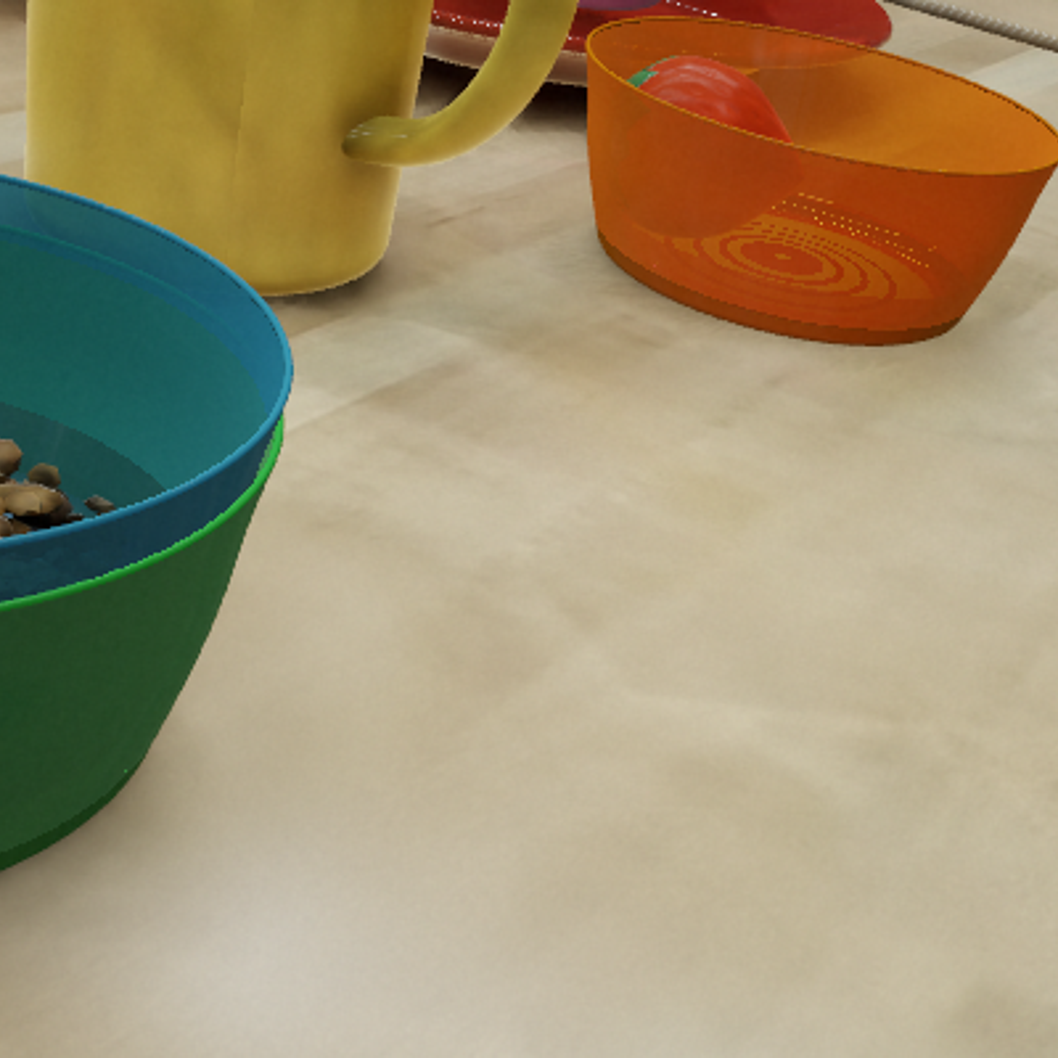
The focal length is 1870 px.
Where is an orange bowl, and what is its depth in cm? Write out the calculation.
Position in the image: (919, 236)
Endpoints: (587, 132), (1015, 239)
Apparent span = √((1015 - 587)² + (239 - 132)²) = 441 px
Physical span ≈ 10.3 cm
Distance = focal length · physical span / apparent span = 1870 · 10.3 / 441 = 43.7 cm
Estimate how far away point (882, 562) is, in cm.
34.5
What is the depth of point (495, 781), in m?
0.262
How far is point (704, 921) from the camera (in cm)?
24.4
